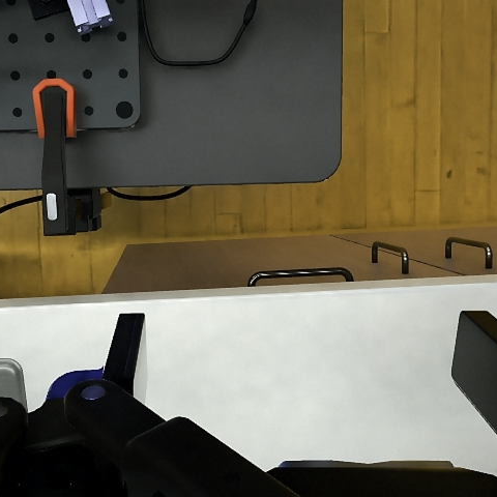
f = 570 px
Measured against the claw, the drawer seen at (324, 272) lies right.
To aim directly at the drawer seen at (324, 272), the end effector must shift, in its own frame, down.
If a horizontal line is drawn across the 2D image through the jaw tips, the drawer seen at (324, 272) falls above it.
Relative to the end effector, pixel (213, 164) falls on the left.
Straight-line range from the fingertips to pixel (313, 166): 28.2 cm.
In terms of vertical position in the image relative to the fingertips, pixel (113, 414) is further down.
